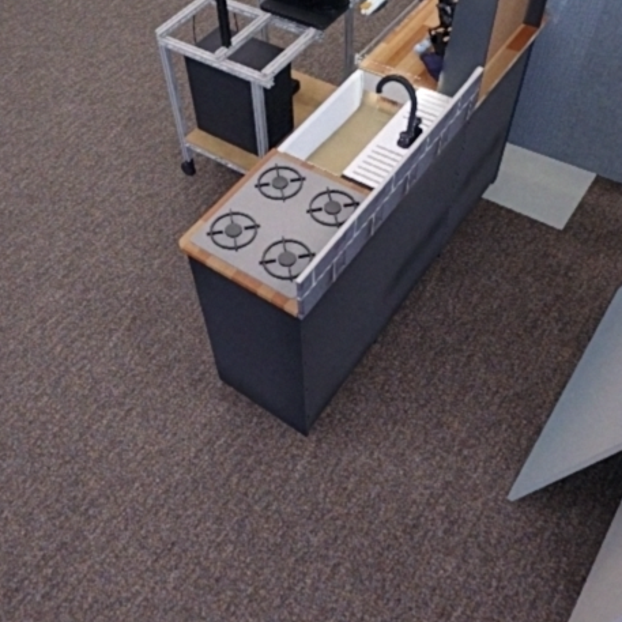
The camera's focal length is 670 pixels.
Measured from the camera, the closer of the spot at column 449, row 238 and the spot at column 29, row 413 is the spot at column 29, row 413.
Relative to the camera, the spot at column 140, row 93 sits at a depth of 233 cm.
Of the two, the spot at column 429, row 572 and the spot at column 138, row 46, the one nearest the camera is the spot at column 429, row 572.
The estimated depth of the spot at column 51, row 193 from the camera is 206 cm.
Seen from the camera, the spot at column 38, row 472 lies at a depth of 155 cm.
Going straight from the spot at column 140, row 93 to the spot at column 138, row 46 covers 30 cm.
